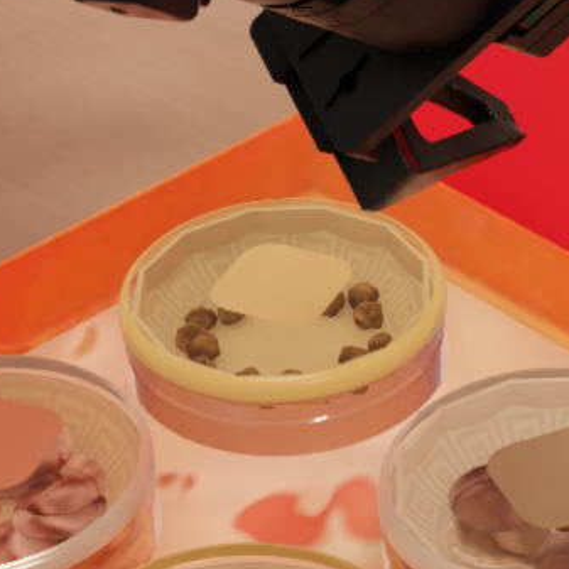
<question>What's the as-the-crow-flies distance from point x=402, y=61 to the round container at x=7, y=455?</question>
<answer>224 mm.</answer>
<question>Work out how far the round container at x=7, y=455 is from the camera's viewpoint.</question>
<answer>767 mm.</answer>
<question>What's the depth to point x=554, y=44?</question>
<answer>612 mm.</answer>
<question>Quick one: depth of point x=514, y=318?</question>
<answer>859 mm.</answer>
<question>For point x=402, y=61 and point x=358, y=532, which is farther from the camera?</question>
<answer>Point x=358, y=532.</answer>
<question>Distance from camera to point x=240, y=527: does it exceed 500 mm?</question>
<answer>Yes.</answer>
